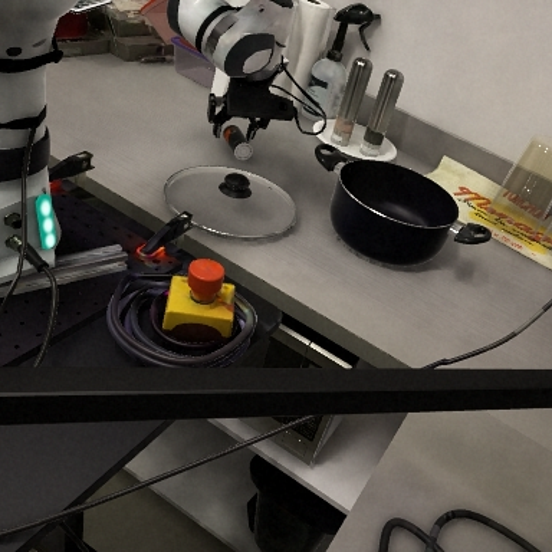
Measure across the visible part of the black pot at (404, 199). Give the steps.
Actual span: about 29.1 cm
Opposite edges: (332, 196), (485, 242)
Span in the image = sqrt((485 - 332)^2 + (242 - 196)^2) = 160 px
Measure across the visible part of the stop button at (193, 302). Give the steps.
Actual span: about 7.7 cm
Opposite edges: (168, 298), (234, 310)
Span in the image = sqrt((234 - 168)^2 + (310 - 298)^2) = 67 px
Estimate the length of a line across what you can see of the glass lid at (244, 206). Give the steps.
Actual span: about 24.3 cm
Opposite edges: (164, 186), (295, 219)
Span in the image = sqrt((295 - 164)^2 + (219 - 186)^2) = 135 px
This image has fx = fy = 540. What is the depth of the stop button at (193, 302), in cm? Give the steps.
Distance from the camera = focal length * actual span / span in the image = 540 * 7.7 / 67 = 62.1 cm
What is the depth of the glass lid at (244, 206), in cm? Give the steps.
Distance from the camera = focal length * actual span / span in the image = 540 * 24.3 / 135 = 97.2 cm
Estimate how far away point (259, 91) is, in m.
1.047
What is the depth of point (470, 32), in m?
1.314
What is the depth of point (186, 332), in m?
0.637
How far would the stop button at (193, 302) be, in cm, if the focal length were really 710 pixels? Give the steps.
Distance from the camera = focal length * actual span / span in the image = 710 * 7.7 / 67 = 81.6 cm
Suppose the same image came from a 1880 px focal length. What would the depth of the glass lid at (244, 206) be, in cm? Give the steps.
Distance from the camera = focal length * actual span / span in the image = 1880 * 24.3 / 135 = 338.4 cm
